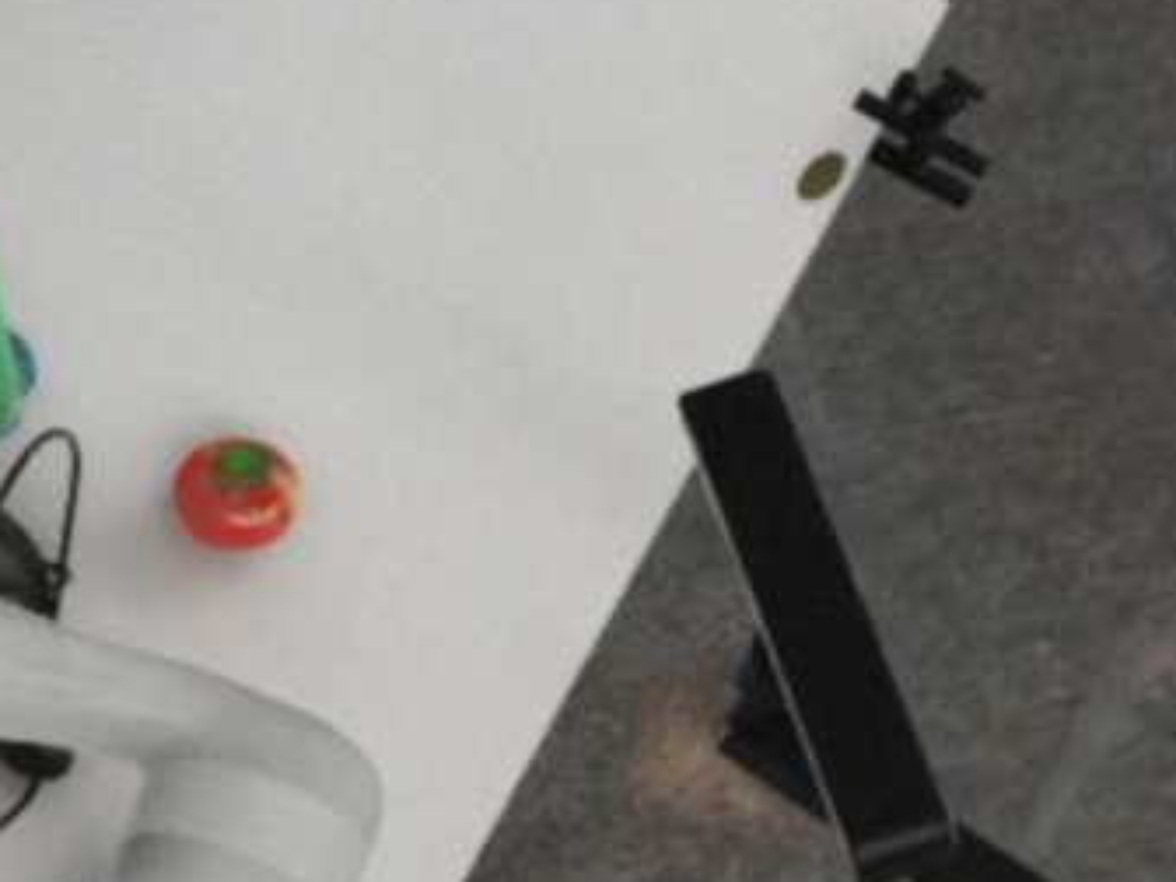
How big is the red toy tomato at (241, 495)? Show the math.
Physical size ≈ 6.2 cm
Edge pixels: (171, 495), (301, 495)
Size in pixels = 301 − 171 = 130 px
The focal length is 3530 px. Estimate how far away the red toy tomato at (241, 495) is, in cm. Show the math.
Depth = focal length × physical size ÷ size in pixels = 3530 × 6.2 ÷ 130 = 168.4 cm
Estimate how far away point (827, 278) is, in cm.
272.2
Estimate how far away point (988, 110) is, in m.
2.816
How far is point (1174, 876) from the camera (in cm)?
257.1
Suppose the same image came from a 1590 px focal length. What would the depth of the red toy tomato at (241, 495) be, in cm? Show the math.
Depth = focal length × physical size ÷ size in pixels = 1590 × 6.2 ÷ 130 = 75.8 cm
